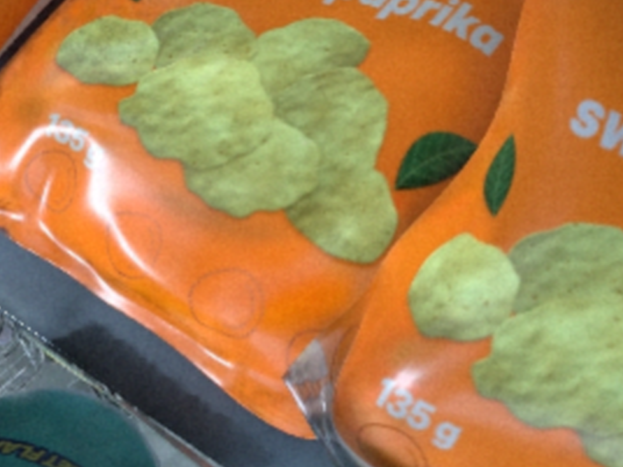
> Please report the distance between the lens and the spot at pixel (231, 42). (Unit: inches) Answer in a sentence.
It's roughly 14.8 inches from the lens.
> What's the camera's distance to the spot at pixel (531, 245)? (Unit: inches) Answer in a sentence.
I'd say 11.5 inches.
> depth from camera for the spot at pixel (507, 368)
(Unit: inches) Tell me briefly.
Looks like 11.3 inches.
> Measure the straight-line distance from the spot at pixel (231, 42) to the spot at pixel (224, 307). (Unit: inches) Tell me briefly.
Looks like 4.4 inches.
> Need depth of the spot at pixel (440, 61) from the camera. (Unit: inches) Answer in a sentence.
It's roughly 14.2 inches from the lens.
> What's the as-the-crow-flies distance from the spot at pixel (89, 289) to the spot at pixel (507, 368)? (Unit: inches) Tell me briefly.
Somewhere around 7.3 inches.
> What is the true 3D distance from the spot at pixel (219, 145) to the spot at pixel (531, 245)? (Unit: inches) Tell me briefly.
Just about 5.5 inches.
> Does the spot at pixel (219, 145) lie beyond 6 inches of the camera? Yes or no?
yes
